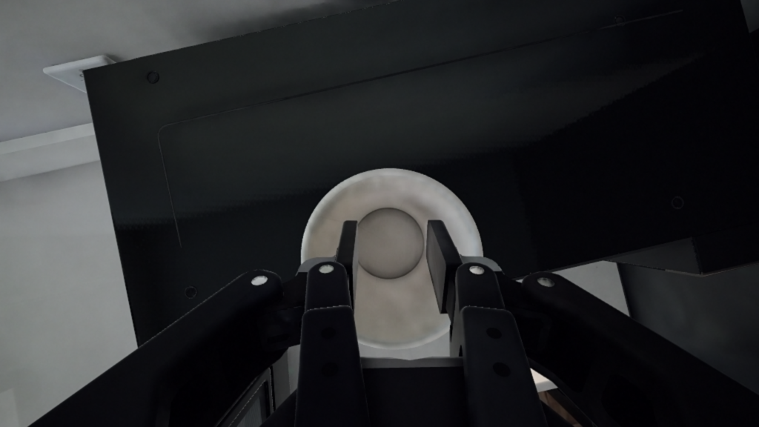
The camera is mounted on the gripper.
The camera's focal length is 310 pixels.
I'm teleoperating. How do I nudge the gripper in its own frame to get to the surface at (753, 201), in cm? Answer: right 33.0, down 3.4, forward 13.4
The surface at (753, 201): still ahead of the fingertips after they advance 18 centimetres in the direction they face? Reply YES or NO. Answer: NO
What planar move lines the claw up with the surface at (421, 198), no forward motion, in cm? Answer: right 1.8, up 0.2
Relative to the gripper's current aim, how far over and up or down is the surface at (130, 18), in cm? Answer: left 25.6, up 12.1
